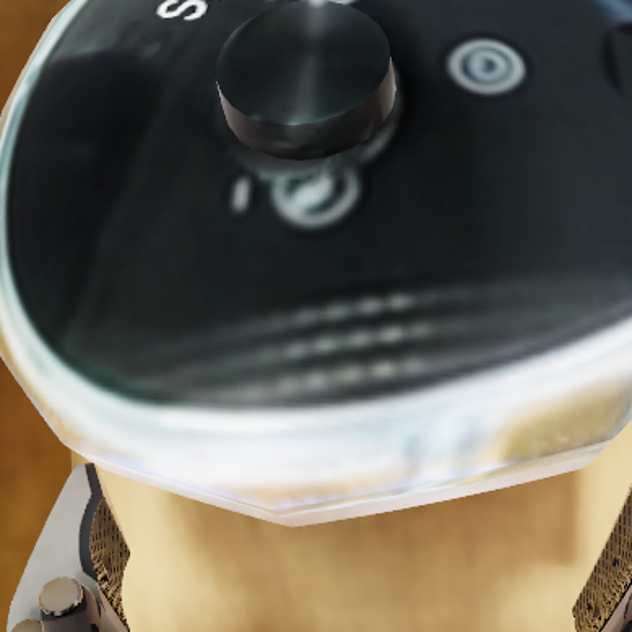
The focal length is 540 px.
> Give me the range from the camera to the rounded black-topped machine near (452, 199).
0.07 meters
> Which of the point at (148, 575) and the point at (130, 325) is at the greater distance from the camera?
the point at (148, 575)
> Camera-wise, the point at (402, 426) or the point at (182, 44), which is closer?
the point at (402, 426)
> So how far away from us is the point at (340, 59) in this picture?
0.07 meters
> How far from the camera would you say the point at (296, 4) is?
0.08 meters
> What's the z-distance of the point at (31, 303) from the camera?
0.08 meters
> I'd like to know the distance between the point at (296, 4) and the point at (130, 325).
0.06 meters
